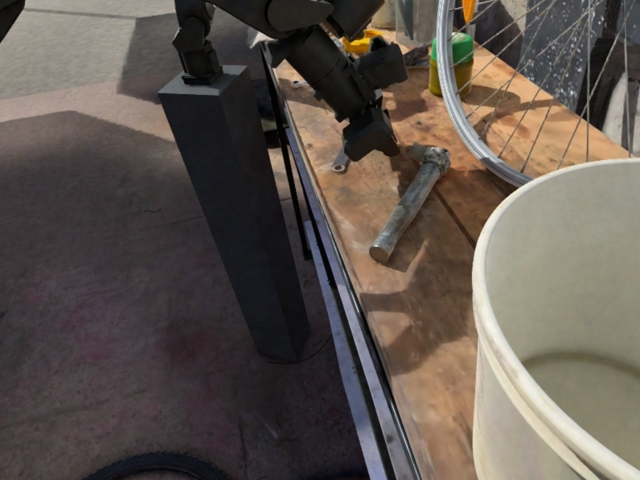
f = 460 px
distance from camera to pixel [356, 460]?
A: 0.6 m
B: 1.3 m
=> B
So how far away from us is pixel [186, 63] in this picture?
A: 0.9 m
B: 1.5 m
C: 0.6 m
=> A
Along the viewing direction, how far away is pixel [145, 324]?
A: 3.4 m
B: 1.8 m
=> B
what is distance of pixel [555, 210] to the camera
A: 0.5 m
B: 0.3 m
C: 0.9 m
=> B
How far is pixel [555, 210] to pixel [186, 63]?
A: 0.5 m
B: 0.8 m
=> B
